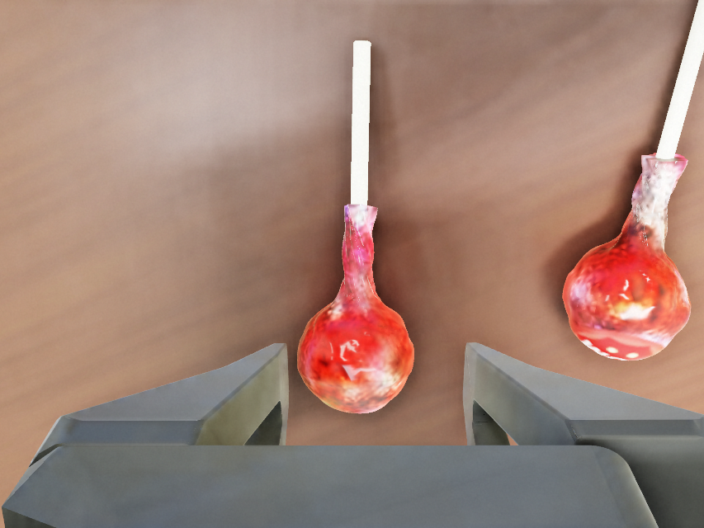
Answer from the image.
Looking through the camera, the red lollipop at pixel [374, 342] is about 17.2 cm away.
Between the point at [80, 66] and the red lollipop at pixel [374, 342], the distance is 8.6 cm.
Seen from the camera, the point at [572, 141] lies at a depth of 17.9 cm.
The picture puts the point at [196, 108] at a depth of 17.8 cm.
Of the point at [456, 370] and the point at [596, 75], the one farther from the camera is the point at [456, 370].
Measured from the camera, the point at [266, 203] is 18.5 cm away.
